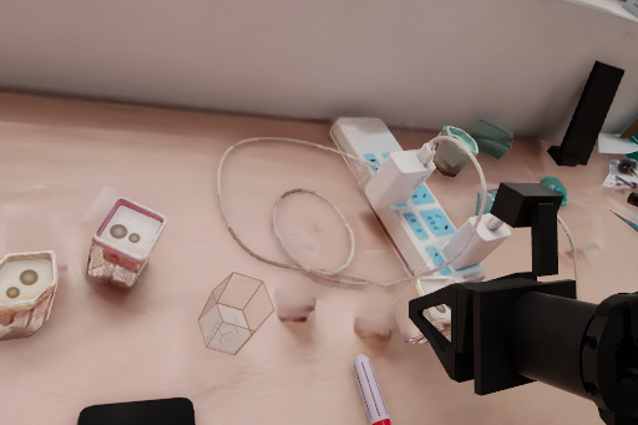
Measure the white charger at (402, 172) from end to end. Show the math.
Actual size ~ 8.5 cm
Endpoints: (372, 208), (427, 143)
Apparent size = sqrt((427 - 372)**2 + (208 - 143)**2) = 85 px
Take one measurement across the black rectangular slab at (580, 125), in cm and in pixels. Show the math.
Actual size ~ 16.9 cm
Endpoints: (563, 165), (607, 63)
Apparent size = sqrt((607 - 563)**2 + (165 - 63)**2) = 111 px
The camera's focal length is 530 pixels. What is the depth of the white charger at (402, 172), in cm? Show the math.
Depth = focal length * actual size / apparent size = 530 * 8.5 / 85 = 53.0 cm
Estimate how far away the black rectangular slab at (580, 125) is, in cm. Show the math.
Depth = focal length * actual size / apparent size = 530 * 16.9 / 111 = 80.7 cm
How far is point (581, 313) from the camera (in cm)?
32.2
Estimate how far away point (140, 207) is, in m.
0.388
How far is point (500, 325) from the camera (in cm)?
35.2
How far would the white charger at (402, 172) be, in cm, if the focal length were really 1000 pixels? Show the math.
Depth = focal length * actual size / apparent size = 1000 * 8.5 / 85 = 100.0 cm
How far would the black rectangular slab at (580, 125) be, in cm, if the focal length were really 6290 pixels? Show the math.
Depth = focal length * actual size / apparent size = 6290 * 16.9 / 111 = 957.7 cm
